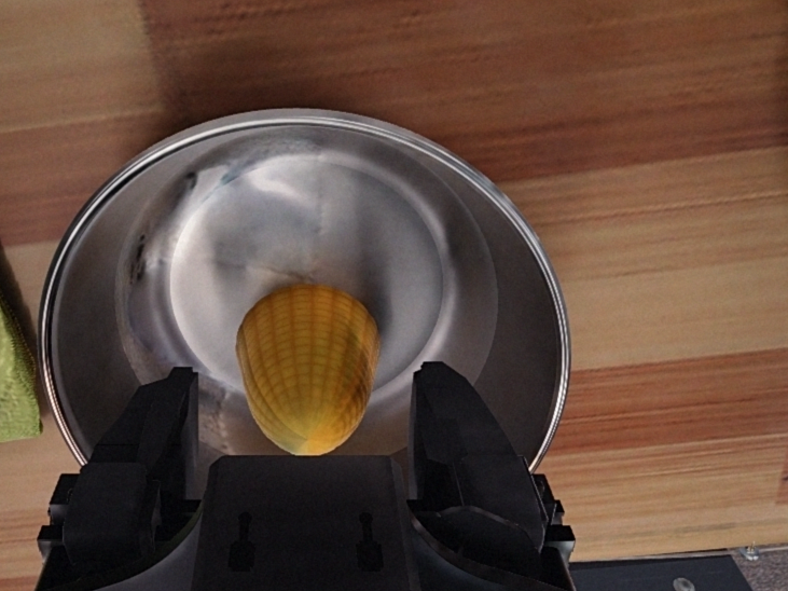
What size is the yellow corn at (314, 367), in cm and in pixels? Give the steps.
Real span ≈ 3.9 cm
Opposite edges: (243, 385), (380, 351)
Span in pixels = sqrt((380 - 243)^2 + (385 - 351)^2) = 141 px
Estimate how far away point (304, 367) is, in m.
0.182
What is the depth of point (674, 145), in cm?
18.7
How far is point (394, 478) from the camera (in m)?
0.107
